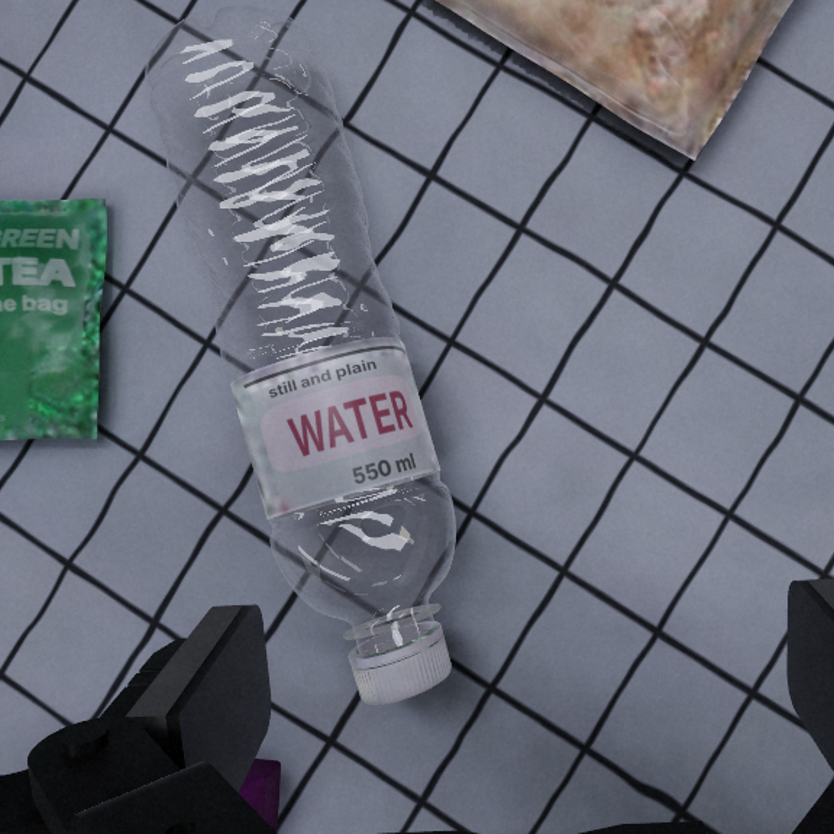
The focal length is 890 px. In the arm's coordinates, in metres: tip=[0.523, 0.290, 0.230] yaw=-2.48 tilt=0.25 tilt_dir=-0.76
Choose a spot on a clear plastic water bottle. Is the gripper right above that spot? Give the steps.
Clear plastic water bottle: pixel (242, 83)
Spot straight below the gripper: (534, 544)
Error right in the picture: about -0.081 m
Error up in the picture: about 0.149 m
Picture right, in the arm's axes = (cos(yaw), sin(yaw)) = (cos(-2.48), sin(-2.48)) = (-0.789, -0.614)
Picture up, in the arm's axes = (-sin(yaw), cos(yaw)) = (0.614, -0.789)
Move = error right * picture right + error up * picture up = -0.081 * (-0.789, -0.614) + 0.149 * (0.614, -0.789) = (0.155, -0.068) m
Goal = tip + move = (0.523, 0.290) + (0.155, -0.068) = (0.678, 0.222) m
Distance to move = sqrt(0.155^2 + (-0.068)^2) = 0.169 m
Lined up (within 0.02 m)? 0.169 >= 0.02, so no
